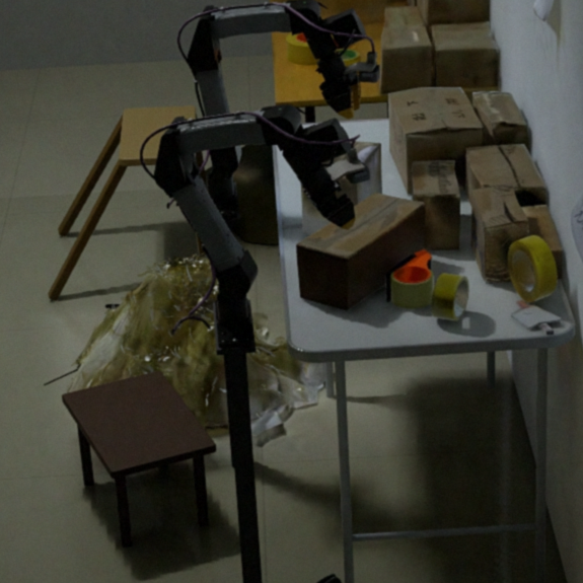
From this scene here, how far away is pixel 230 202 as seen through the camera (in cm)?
461.2

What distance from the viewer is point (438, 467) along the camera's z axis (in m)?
4.91

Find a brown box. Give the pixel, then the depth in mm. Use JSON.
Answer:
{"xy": [504, 221], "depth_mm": 4161}

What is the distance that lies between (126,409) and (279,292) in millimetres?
1131

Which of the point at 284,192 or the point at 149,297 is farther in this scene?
the point at 149,297

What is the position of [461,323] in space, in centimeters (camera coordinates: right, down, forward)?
(35.1, 6.7, 405.4)

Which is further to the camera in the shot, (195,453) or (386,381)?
(386,381)

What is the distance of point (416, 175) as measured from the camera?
440.0 cm

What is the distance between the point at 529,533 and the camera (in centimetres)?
463.7

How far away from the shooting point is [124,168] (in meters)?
5.66

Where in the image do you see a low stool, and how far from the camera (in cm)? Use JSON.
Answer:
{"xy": [118, 418], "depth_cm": 473.6}

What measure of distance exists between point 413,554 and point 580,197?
114.8 centimetres

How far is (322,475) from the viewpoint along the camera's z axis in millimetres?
4910

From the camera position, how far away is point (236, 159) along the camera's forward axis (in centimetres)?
455.2

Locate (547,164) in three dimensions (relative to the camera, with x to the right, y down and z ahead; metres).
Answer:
(0.569, -0.282, 4.383)

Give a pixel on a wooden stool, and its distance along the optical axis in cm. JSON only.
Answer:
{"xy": [135, 130], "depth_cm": 581.7}

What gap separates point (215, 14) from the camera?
441.3 cm

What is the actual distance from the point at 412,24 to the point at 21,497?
5.355 ft

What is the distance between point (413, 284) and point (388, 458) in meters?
0.97

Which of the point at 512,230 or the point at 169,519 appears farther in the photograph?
the point at 169,519
